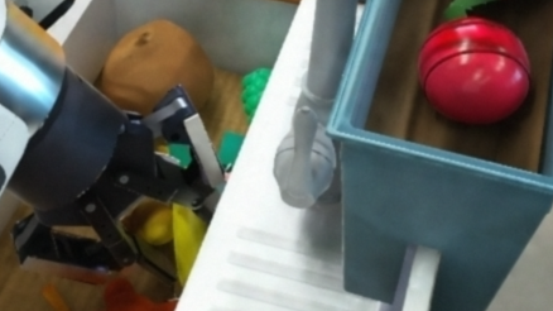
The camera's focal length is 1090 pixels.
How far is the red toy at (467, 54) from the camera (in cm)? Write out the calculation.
Real span ~ 6.0 cm
Edge pixels: (449, 7), (494, 122)
Span in pixels = sqrt((494 - 449)**2 + (122 - 7)**2) = 123 px
Distance from the camera = focal length * real span / span in pixels = 1090 * 6.0 / 123 = 53.2 cm
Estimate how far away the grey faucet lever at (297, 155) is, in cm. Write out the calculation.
Real span ~ 3.3 cm
Edge pixels: (277, 145), (333, 174)
Span in pixels = sqrt((333 - 277)**2 + (174 - 145)**2) = 63 px
Distance from the camera = focal length * real span / span in pixels = 1090 * 3.3 / 63 = 57.1 cm
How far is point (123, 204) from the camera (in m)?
0.64
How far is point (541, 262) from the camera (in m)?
1.30
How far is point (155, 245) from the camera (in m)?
0.72
